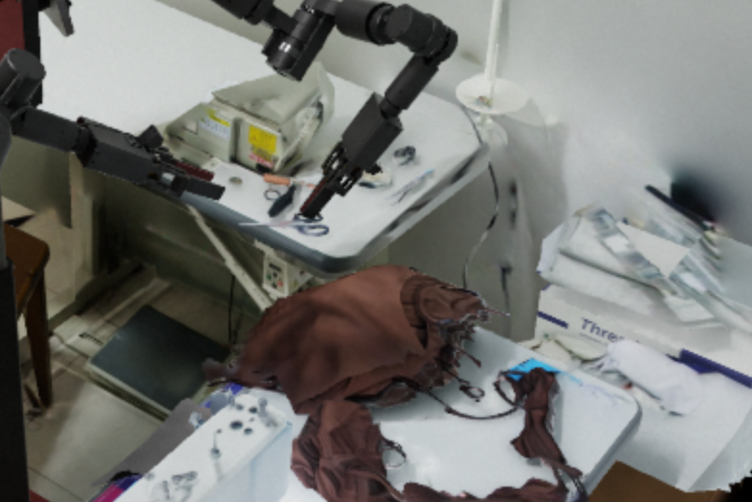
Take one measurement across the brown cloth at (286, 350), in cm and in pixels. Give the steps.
True span ≈ 31.4 cm
Edges: (208, 380), (401, 307)
Span in the image = √((401 − 208)² + (380 − 307)²) = 206 px
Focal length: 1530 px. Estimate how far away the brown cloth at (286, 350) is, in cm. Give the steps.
Distance from the camera = focal length × true span ÷ span in the image = 1530 × 31.4 ÷ 206 = 233.2 cm
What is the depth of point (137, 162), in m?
2.15
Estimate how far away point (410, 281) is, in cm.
235.6
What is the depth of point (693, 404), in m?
2.49
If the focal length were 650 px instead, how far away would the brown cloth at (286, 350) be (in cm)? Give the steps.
Distance from the camera = focal length × true span ÷ span in the image = 650 × 31.4 ÷ 206 = 99.1 cm
